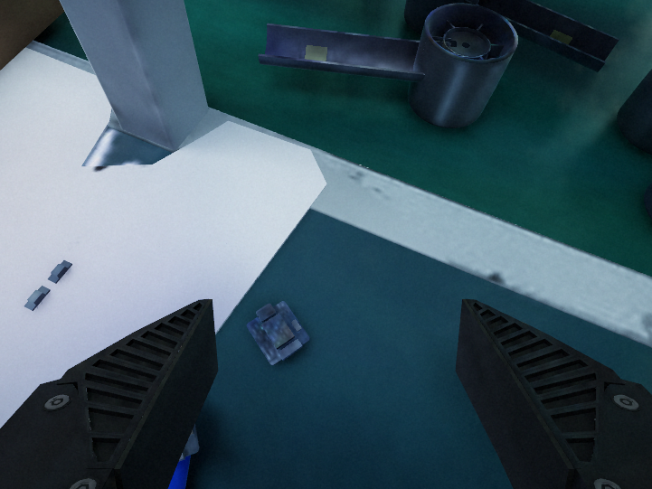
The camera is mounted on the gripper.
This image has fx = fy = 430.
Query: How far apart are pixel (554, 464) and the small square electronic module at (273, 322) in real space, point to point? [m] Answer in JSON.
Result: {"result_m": 0.160}
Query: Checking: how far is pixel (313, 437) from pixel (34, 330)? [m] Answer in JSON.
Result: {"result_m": 0.151}
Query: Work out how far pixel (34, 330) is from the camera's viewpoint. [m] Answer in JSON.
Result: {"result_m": 0.224}
